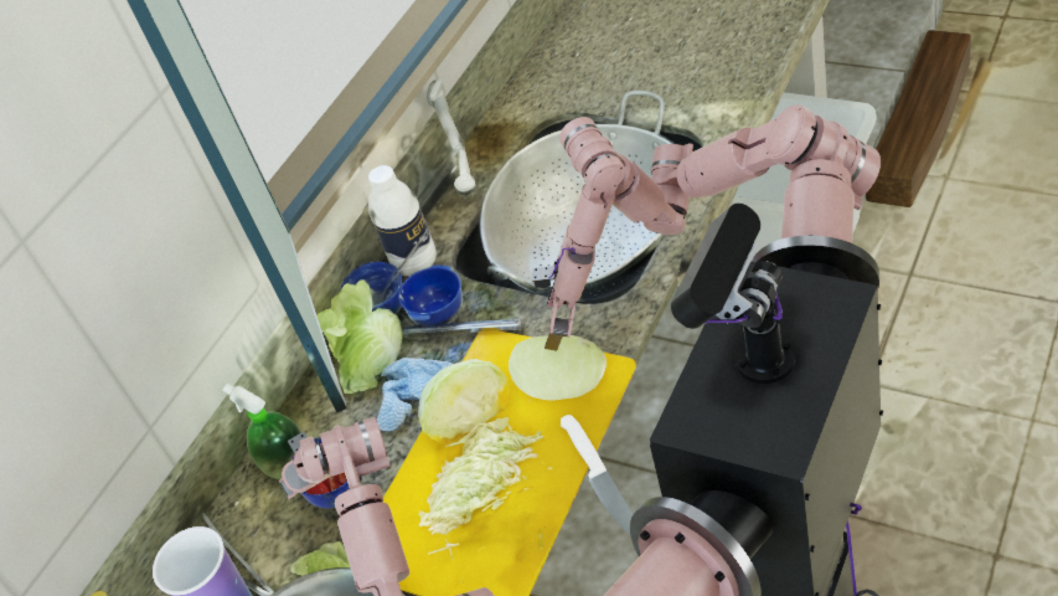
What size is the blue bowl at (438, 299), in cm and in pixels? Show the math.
Physical span ≈ 11.3 cm
Edge pixels: (399, 300), (461, 291)
Span in the image = √((461 - 399)² + (300 - 291)²) = 63 px
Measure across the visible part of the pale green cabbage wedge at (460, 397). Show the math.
Physical span ≈ 15.3 cm
Edge pixels: (420, 423), (502, 371)
Span in the image = √((502 - 420)² + (423 - 371)²) = 97 px
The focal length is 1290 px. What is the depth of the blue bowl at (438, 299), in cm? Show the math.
Distance = focal length · physical span / span in the image = 1290 · 11.3 / 63 = 231.4 cm
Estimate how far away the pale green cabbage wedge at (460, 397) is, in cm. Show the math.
Distance = focal length · physical span / span in the image = 1290 · 15.3 / 97 = 203.5 cm
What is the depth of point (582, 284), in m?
1.896
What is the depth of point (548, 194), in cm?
257.7
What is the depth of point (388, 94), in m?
2.358
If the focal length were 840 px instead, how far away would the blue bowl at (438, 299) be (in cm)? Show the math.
Distance = focal length · physical span / span in the image = 840 · 11.3 / 63 = 150.7 cm
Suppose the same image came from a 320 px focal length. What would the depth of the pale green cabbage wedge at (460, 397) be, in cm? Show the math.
Distance = focal length · physical span / span in the image = 320 · 15.3 / 97 = 50.5 cm
